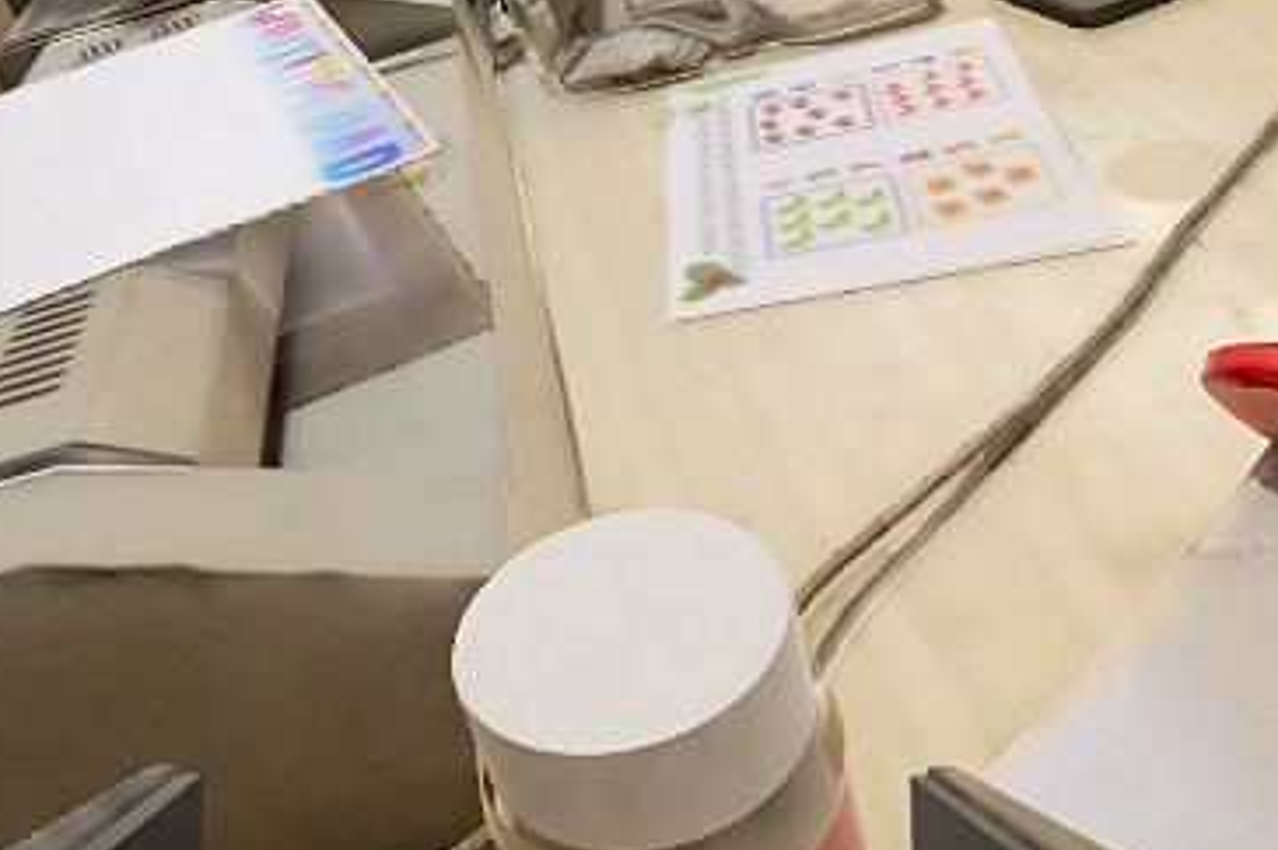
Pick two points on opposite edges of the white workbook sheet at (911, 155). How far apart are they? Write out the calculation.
True span ≈ 15.0 cm
Opposite edges: (669, 197), (1063, 130)
Apparent span = √((1063 - 669)² + (197 - 130)²) = 400 px
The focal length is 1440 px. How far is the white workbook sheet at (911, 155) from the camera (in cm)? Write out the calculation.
Depth = focal length · true span / apparent span = 1440 · 15.0 / 400 = 54.0 cm
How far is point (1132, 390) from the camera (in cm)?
39.8
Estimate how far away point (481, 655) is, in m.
0.216
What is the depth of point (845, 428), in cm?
41.8
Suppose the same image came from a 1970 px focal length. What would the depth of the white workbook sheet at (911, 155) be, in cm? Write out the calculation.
Depth = focal length · true span / apparent span = 1970 · 15.0 / 400 = 73.9 cm
